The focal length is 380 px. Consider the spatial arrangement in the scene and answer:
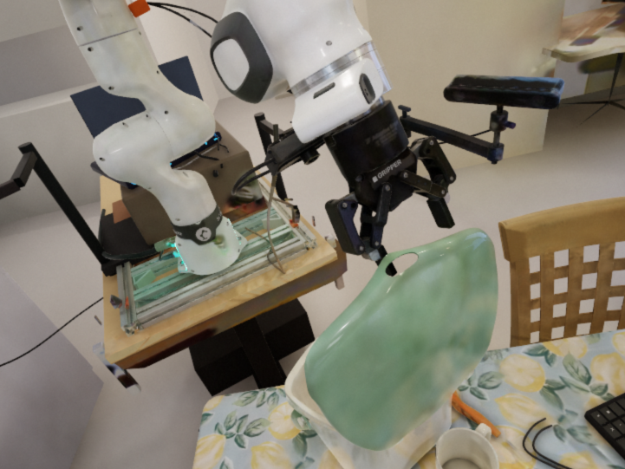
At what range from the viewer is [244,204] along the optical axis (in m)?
1.178

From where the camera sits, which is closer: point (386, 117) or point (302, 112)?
point (302, 112)

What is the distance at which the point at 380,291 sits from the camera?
0.366 metres

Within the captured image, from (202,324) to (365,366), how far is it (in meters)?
0.679

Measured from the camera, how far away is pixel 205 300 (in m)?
0.947

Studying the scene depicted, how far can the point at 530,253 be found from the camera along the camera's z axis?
0.792 metres

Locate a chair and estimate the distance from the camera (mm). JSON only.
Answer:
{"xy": [534, 241], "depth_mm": 786}

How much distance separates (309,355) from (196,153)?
34.26 inches

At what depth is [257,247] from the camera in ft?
3.375

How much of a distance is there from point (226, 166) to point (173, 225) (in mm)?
288

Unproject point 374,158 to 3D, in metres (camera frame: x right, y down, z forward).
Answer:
(0.058, -0.072, 0.360)

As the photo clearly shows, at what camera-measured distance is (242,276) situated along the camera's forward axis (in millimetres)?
974

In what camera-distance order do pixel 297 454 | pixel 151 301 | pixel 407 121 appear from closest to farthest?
pixel 297 454 < pixel 407 121 < pixel 151 301

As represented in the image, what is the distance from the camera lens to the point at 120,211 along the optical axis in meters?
1.329

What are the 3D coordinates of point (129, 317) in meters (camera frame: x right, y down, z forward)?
(-0.440, 0.200, 0.913)

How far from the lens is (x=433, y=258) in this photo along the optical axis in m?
0.392

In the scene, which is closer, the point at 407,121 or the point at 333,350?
the point at 333,350

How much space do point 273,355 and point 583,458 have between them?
1155mm
